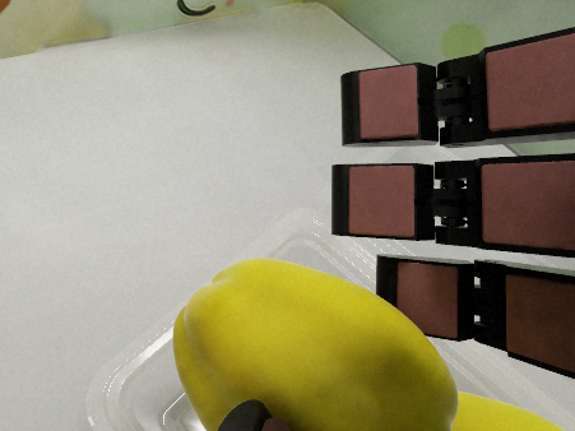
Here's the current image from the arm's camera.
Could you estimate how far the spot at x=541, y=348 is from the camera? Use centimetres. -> 14.1
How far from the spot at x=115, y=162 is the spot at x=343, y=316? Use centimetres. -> 25.9
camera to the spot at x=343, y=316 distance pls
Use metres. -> 0.134
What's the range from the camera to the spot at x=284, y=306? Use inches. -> 5.2
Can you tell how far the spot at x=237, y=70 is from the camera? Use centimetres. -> 44.0
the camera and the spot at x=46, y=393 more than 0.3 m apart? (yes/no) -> no
